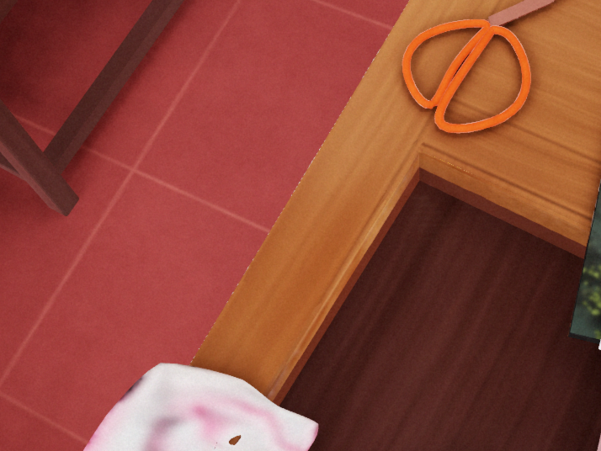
- point (247, 435) camera distance: 25.6 inches
- range to point (169, 443): 25.2 inches
- point (125, 413) to the orange scissors near (531, 2) dist: 16.7 inches
- viewer distance to point (596, 229): 26.1 inches
- estimated depth of the orange scissors near (531, 2): 29.2 inches
- point (202, 418) ↔ point (174, 421) distance: 0.7 inches
- Distance (point (169, 443), point (596, 229)): 12.6 inches
